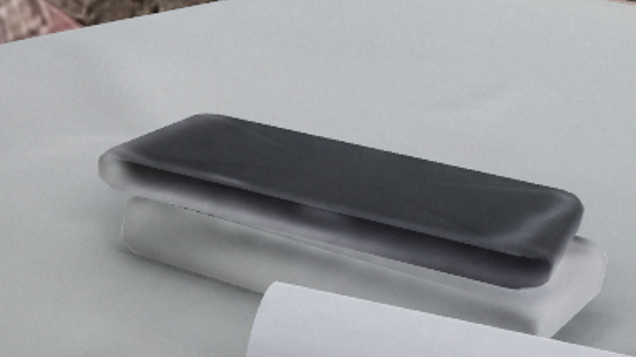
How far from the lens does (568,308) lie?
456mm

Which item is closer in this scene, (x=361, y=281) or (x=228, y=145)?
(x=361, y=281)

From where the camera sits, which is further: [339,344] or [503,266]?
[503,266]

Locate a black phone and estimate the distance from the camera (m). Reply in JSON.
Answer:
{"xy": [201, 155], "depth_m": 0.493}

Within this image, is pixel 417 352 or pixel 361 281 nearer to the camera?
pixel 417 352

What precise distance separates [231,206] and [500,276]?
0.091 metres

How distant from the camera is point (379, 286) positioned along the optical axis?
441 mm

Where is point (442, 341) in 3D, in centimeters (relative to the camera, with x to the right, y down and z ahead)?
(3.2, 4.1, 36.2)

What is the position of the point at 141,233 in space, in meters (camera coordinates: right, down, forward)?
(-0.058, 0.018, 0.478)

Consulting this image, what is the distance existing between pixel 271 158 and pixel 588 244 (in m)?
0.114

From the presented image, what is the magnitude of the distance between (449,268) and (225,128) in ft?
0.412

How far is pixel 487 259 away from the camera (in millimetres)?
435

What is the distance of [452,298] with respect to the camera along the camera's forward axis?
1.413 feet

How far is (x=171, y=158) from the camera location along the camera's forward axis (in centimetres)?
48.5

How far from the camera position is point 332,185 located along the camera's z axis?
0.479 m

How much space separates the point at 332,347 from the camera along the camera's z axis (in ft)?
1.193

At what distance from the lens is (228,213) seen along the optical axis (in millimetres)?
465
